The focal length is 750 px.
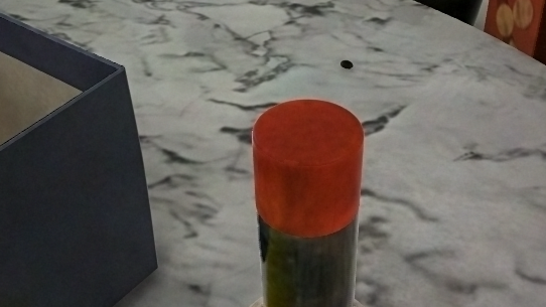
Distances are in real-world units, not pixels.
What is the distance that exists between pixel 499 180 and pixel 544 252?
5.6 cm

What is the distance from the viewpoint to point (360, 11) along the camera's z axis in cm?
58.0

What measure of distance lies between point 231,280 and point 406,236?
95mm

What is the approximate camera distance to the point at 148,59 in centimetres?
53.1

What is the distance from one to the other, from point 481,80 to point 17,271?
0.34 m

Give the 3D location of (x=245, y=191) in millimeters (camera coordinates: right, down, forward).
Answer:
(-16, 22, 421)

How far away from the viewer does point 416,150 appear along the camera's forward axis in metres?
0.45

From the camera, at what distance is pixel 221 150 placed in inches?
17.73

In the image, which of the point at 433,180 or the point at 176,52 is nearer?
the point at 433,180

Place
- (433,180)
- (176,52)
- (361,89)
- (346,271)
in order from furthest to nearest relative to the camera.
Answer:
1. (176,52)
2. (361,89)
3. (433,180)
4. (346,271)

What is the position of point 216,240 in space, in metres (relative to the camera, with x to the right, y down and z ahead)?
(-0.030, 0.046, 0.392)

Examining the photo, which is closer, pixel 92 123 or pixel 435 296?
pixel 92 123

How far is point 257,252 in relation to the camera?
38.5cm

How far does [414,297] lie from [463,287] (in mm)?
25

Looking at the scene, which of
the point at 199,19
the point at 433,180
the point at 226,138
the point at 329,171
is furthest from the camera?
the point at 199,19

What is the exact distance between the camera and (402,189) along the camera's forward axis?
0.42 meters

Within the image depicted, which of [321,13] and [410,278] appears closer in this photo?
[410,278]

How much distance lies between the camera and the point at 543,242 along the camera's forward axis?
1.278ft

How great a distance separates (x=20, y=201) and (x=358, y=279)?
0.566ft

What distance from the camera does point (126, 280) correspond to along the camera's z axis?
35.1cm

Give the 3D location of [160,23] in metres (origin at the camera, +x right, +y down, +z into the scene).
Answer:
(-0.086, -0.100, 0.571)

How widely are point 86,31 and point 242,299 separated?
0.29 meters

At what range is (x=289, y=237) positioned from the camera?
0.581 ft
